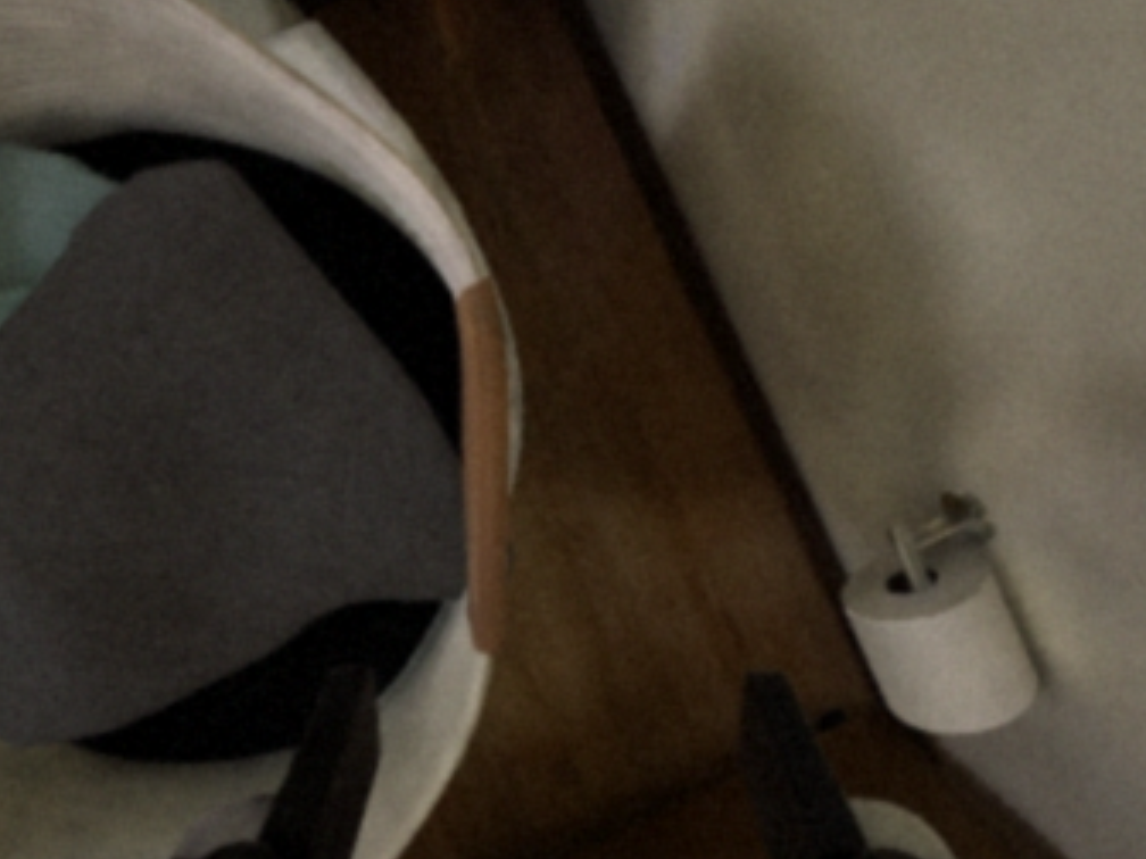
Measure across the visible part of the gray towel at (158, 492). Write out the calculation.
Physical span ≈ 19.2 cm
Endpoints: (44, 278), (248, 660)
Span in the image = √((248 − 44)² + (660 − 278)²) = 433 px
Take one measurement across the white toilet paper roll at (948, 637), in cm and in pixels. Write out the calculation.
Physical span ≈ 11.3 cm
Endpoints: (873, 670), (1008, 612)
Span in the image = √((1008 − 873)² + (670 − 612)²) = 147 px
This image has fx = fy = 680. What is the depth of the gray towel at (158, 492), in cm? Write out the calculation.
Depth = focal length × physical span ÷ span in the image = 680 × 19.2 ÷ 433 = 30.2 cm
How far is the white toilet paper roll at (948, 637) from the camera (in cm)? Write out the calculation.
Depth = focal length × physical span ÷ span in the image = 680 × 11.3 ÷ 147 = 52.3 cm
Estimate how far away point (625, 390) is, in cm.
103.8
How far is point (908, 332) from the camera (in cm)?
53.0
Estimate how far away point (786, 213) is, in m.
0.634
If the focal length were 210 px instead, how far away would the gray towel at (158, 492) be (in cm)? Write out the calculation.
Depth = focal length × physical span ÷ span in the image = 210 × 19.2 ÷ 433 = 9.3 cm
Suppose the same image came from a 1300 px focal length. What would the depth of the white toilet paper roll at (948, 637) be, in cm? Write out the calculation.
Depth = focal length × physical span ÷ span in the image = 1300 × 11.3 ÷ 147 = 99.9 cm
